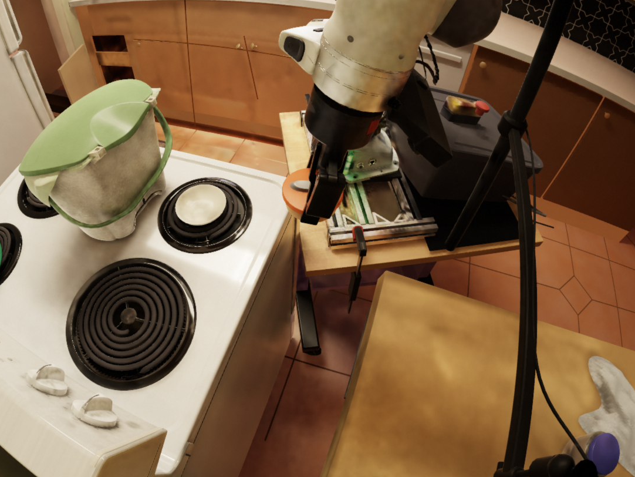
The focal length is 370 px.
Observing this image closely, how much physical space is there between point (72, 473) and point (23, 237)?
629mm

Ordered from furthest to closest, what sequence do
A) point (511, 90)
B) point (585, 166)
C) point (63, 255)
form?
point (585, 166) > point (511, 90) > point (63, 255)

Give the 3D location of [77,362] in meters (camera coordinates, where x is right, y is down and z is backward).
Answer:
(-0.394, 0.208, -0.494)

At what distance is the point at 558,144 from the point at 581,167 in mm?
232

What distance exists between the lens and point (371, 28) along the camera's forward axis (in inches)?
9.71

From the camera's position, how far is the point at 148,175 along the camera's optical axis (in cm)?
64.7

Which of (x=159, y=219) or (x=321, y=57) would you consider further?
(x=159, y=219)

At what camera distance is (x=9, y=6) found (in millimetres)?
656

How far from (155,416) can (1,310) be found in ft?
1.31

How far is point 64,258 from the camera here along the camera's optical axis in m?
0.61

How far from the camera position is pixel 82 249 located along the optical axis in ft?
2.05

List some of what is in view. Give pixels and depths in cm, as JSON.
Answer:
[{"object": "cloth", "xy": [631, 417], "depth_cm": 47.8}, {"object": "grey bin", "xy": [100, 119], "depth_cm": 49.9}, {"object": "pale green liner", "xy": [46, 181], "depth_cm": 44.4}, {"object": "stove knob", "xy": [45, 376], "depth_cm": 30.5}]

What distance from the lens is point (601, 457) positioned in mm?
383

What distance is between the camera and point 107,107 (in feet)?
1.69

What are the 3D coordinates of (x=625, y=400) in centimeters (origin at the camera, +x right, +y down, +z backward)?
(62.2, 32.5, -50.3)

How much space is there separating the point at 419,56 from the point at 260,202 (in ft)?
4.03

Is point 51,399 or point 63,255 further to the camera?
point 63,255

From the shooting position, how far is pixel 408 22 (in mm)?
236
